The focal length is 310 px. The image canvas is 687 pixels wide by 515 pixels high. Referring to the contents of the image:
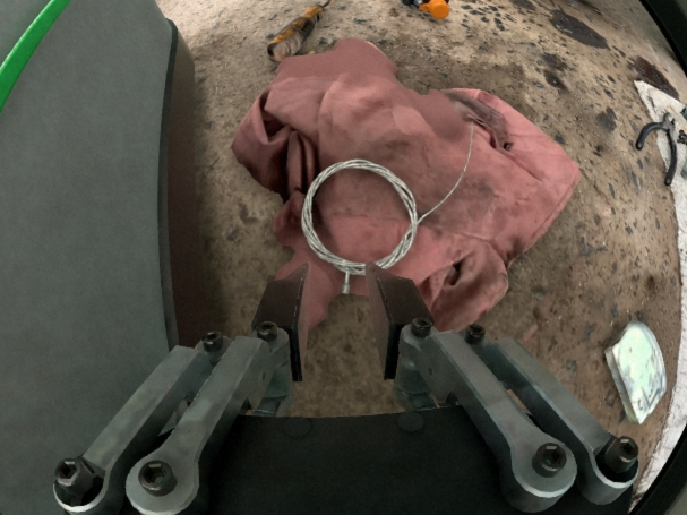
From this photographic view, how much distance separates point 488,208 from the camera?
8.83 inches

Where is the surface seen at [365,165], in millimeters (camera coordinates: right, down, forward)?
(16, -67, 225)

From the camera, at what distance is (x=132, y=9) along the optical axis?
14.4cm

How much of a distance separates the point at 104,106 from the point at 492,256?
26.5 centimetres

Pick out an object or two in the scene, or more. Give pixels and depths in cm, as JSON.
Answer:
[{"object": "silver coiled cable", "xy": [309, 235], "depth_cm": 21.6}, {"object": "silvery cover", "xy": [636, 370], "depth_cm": 17.0}, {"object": "black handled pliers", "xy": [644, 129], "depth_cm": 23.9}, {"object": "yellow handled screwdriver", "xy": [298, 34], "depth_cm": 29.1}]

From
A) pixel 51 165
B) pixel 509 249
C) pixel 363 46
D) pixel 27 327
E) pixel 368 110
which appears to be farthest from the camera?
pixel 363 46

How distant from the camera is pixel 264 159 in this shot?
0.787ft

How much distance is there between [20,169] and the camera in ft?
0.21

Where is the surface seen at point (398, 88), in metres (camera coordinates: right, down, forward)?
(0.053, -0.153, 0.256)

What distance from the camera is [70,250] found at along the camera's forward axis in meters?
0.09

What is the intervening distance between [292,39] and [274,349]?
0.34 meters

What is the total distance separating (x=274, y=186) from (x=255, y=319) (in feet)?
0.61

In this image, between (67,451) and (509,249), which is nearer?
(67,451)

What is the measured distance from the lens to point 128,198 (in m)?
0.13

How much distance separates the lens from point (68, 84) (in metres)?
0.09

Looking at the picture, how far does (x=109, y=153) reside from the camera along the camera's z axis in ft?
0.39

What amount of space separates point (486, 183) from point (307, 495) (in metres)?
0.25

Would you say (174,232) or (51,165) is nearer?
(51,165)
